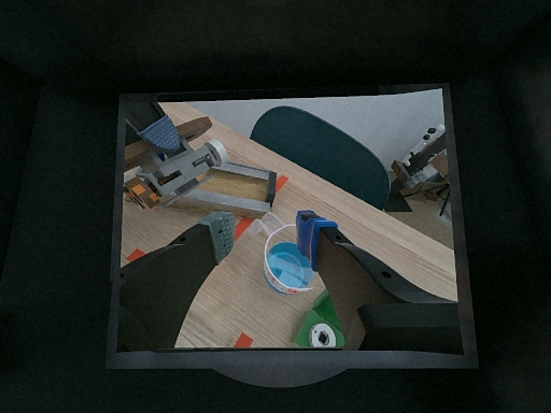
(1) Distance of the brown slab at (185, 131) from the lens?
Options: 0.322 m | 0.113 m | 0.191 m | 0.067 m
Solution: 0.191 m
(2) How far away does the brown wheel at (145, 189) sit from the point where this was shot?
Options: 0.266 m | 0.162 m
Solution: 0.162 m
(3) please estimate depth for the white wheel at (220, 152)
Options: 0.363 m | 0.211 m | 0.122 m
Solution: 0.211 m
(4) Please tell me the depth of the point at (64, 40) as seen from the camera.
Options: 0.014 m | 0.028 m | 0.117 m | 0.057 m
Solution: 0.014 m
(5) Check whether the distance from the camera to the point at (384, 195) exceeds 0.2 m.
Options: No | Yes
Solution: Yes
